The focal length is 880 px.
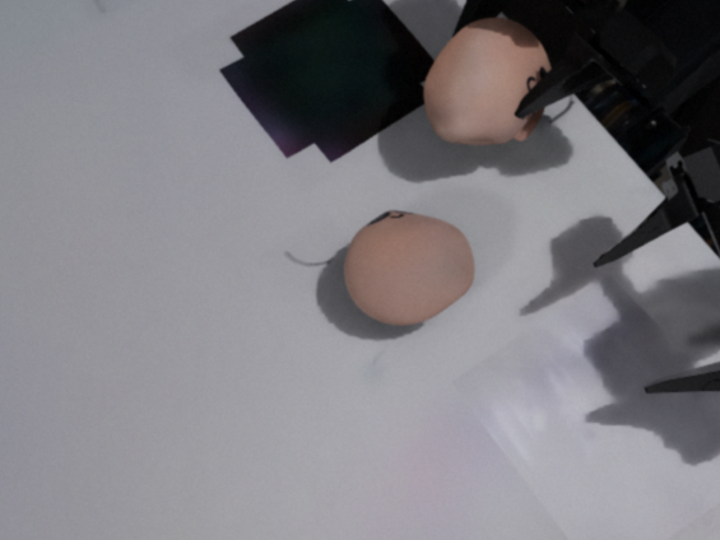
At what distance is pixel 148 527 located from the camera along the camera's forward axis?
62.4 centimetres

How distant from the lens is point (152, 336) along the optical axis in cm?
67.3

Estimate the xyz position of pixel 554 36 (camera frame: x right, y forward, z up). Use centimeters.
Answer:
(36.3, 164.0, 43.5)

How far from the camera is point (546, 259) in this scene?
69.1 centimetres

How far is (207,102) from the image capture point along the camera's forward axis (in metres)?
0.744

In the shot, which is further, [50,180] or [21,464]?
[50,180]

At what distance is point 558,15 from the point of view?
1.656 metres

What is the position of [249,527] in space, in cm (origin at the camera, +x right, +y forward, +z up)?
(-7.8, 62.3, -18.2)

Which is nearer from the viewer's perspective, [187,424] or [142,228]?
[187,424]

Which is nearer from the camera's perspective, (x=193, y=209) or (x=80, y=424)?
(x=80, y=424)

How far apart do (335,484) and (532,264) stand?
8.93 inches

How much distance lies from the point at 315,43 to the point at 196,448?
35.6 cm

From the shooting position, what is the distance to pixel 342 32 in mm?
767

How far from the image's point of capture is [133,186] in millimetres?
717

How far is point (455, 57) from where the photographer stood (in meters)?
0.626

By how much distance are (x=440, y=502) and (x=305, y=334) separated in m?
0.159

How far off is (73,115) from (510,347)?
0.407 metres
